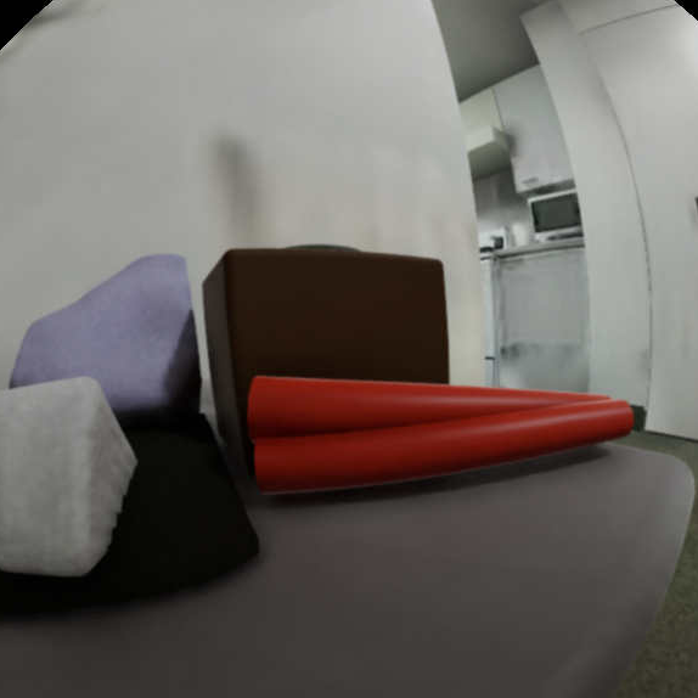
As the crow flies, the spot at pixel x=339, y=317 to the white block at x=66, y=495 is 9.0 centimeters.
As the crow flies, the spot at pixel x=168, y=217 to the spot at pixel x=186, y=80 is 22.8 centimeters.
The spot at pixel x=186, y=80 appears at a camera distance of 34.4 centimeters.
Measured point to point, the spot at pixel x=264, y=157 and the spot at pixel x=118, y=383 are 42.3 centimeters apart.
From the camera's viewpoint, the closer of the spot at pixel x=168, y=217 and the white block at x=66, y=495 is the white block at x=66, y=495.
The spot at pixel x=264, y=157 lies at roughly 41.5 centimeters from the camera.
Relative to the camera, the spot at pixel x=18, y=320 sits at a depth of 26.6 centimeters.
